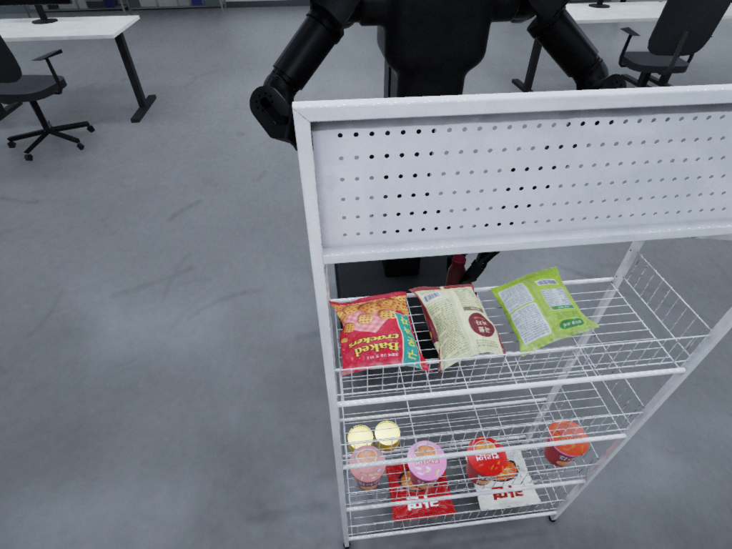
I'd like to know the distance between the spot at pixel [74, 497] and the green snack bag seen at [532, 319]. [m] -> 1.61 meters
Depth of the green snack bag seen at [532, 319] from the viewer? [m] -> 0.82 meters
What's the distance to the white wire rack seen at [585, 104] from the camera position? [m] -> 0.41 meters
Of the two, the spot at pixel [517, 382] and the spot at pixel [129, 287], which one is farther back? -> the spot at pixel [129, 287]
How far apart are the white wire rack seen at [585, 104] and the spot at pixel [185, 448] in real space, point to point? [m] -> 1.67 meters
